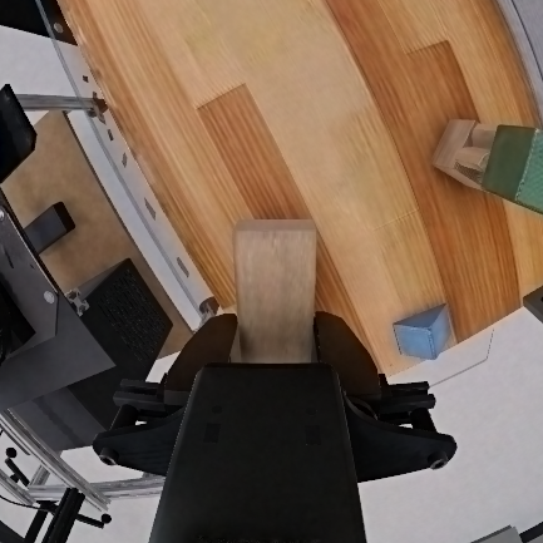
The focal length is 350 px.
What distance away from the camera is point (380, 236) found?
0.657 ft

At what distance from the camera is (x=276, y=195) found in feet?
0.634

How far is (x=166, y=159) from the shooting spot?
0.187m

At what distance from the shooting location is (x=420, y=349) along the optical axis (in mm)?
215

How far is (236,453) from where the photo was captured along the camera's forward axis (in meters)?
0.048

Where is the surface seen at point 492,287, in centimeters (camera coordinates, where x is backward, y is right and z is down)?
(-21.1, 15.5, 1.3)

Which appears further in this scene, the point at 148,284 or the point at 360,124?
the point at 148,284

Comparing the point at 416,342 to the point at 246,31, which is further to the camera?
the point at 416,342

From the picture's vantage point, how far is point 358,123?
0.175 metres

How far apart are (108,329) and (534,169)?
52.3cm

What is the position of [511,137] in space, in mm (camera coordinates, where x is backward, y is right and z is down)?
(-108, 95, -52)

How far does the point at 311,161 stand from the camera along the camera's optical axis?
0.606 ft

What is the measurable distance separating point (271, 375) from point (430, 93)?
180 mm

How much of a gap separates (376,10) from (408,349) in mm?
214

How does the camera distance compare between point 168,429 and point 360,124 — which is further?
point 360,124

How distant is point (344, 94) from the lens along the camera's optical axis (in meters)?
0.169

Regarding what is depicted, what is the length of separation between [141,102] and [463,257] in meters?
0.220
